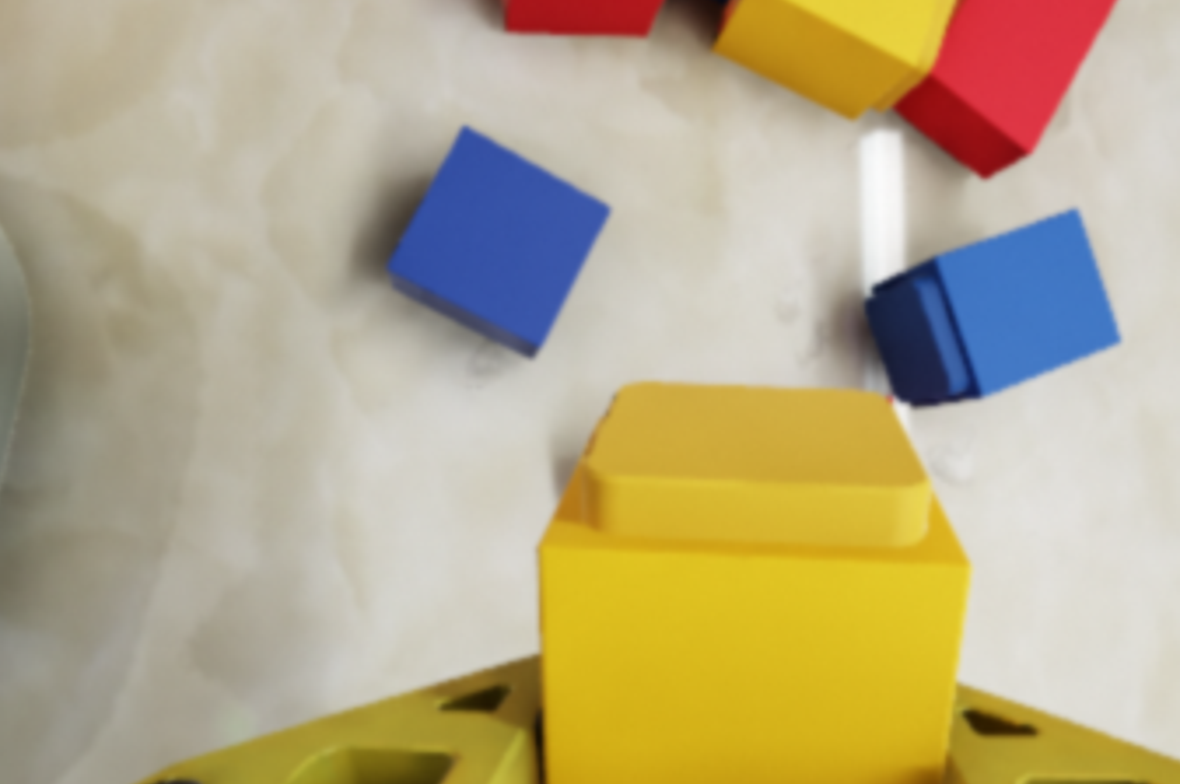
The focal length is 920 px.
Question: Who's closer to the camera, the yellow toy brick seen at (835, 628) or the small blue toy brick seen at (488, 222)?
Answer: yellow toy brick

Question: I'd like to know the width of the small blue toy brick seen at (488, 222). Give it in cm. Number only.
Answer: 3.1

